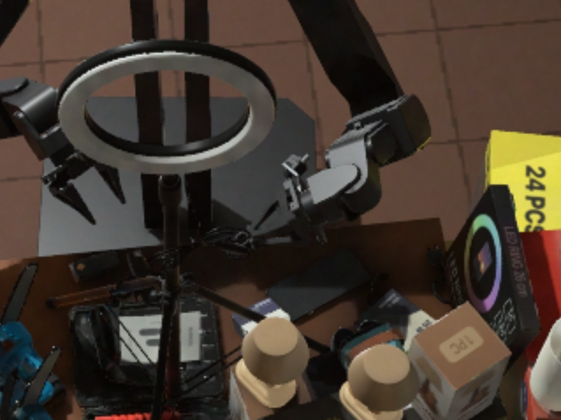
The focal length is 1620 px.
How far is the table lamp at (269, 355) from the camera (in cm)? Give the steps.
Physical span ≈ 9.9 cm
Edge pixels: (247, 333), (295, 381)
Span in the image = √((295 - 247)² + (381 - 333)²) = 68 px
Distance = focal length · physical span / span in the image = 1620 · 9.9 / 68 = 235.9 cm
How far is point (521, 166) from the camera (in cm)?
320.3
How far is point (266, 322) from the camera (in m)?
2.353
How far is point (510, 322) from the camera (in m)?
2.487
